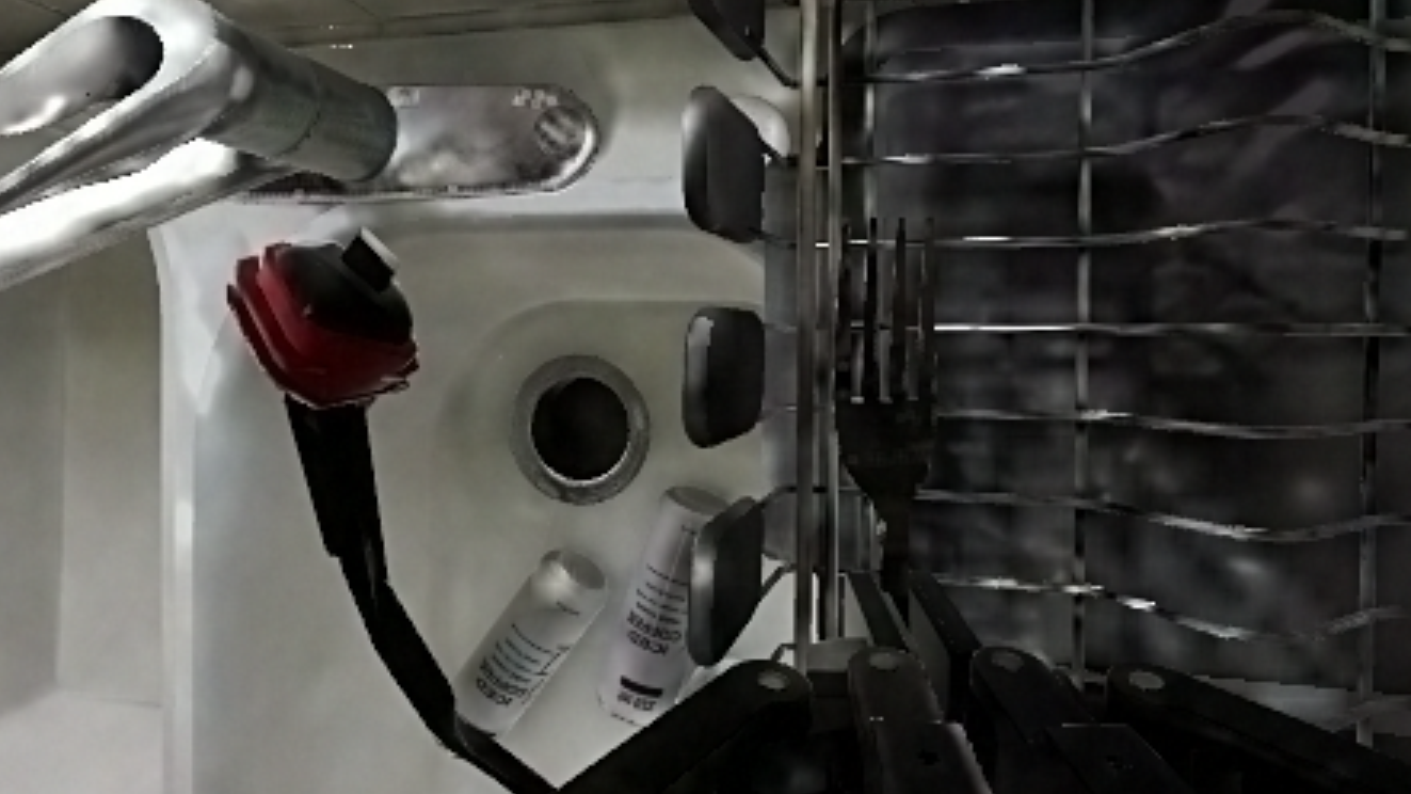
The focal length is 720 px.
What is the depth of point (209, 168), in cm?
29.8
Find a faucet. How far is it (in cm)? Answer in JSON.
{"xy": [487, 129], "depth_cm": 33.2}
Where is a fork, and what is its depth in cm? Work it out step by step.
Position in the image: (900, 465)
Edges: (835, 422), (937, 422)
Size in the image = 937 - 835 = 102 px
Actual size ~ 2.2 cm
Depth = focal length * actual size / size in the image = 720 * 2.2 / 102 = 15.5 cm
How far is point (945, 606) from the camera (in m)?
0.14
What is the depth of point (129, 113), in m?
0.23
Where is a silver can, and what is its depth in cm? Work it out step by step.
Position in the image: (523, 629)
Edges: (498, 618), (559, 664)
Size in the image = sqrt((559 - 498)**2 + (664 - 618)**2) = 76 px
Actual size ~ 5.5 cm
Depth = focal length * actual size / size in the image = 720 * 5.5 / 76 = 52.1 cm
